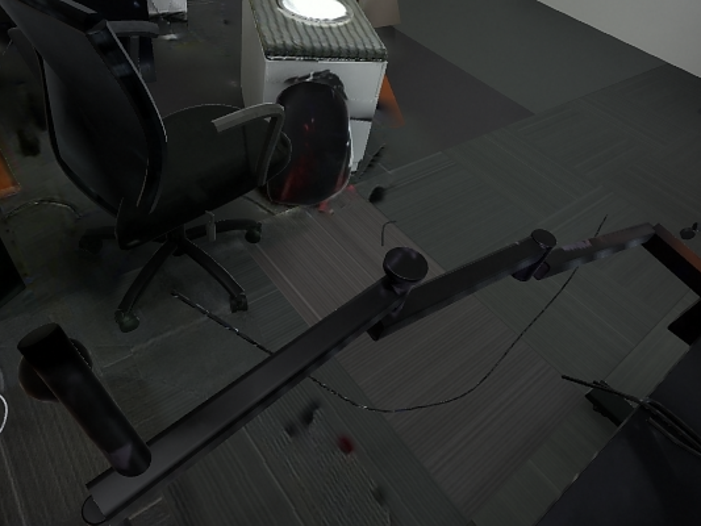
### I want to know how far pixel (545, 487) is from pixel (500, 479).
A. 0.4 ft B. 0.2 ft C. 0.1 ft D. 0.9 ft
A

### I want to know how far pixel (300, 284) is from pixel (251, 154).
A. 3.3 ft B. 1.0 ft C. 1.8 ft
C

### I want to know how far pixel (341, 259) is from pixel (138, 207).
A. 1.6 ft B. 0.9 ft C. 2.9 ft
C

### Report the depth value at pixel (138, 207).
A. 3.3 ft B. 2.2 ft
A

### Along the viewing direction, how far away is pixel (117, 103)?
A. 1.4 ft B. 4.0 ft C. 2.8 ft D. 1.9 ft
C

